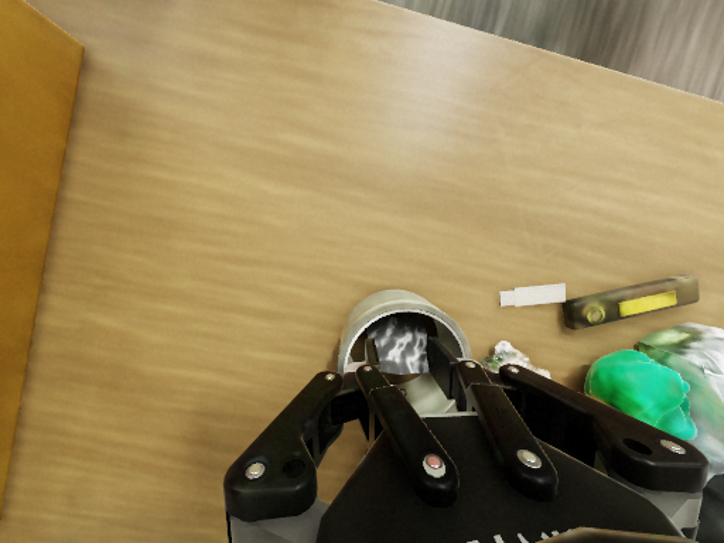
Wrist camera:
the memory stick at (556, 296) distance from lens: 0.20 m
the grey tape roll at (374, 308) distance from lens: 0.15 m
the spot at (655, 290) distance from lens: 0.19 m
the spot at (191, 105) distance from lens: 0.17 m
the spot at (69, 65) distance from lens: 0.16 m
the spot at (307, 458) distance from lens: 0.07 m
